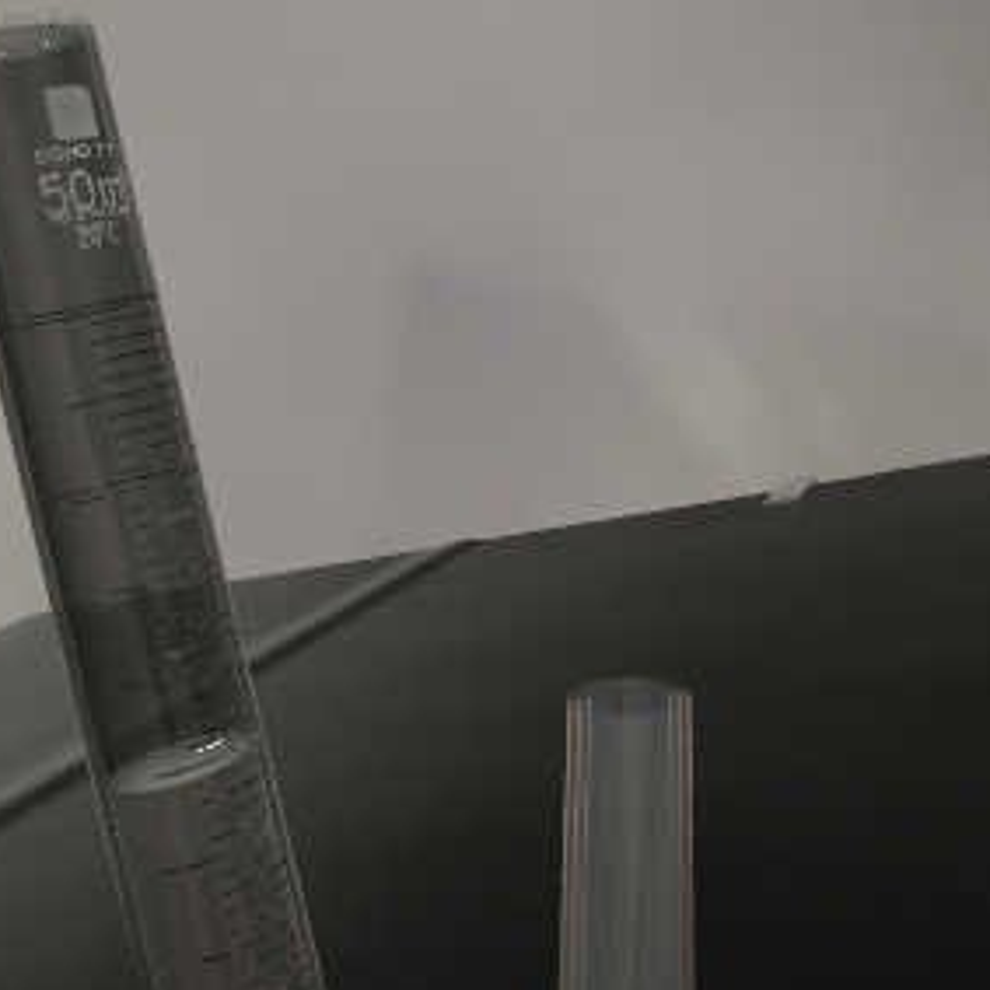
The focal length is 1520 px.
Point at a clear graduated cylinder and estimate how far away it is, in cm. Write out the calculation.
Location: (176, 799)
Opposite edges: (52, 612), (223, 569)
Apparent size = √((223 - 52)² + (612 - 569)²) = 176 px
Physical size ≈ 2.5 cm
Distance = focal length · physical size / apparent size = 1520 · 2.5 / 176 = 21.6 cm
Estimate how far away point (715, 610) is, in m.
0.594
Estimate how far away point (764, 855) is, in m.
0.356
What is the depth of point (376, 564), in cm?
88.5
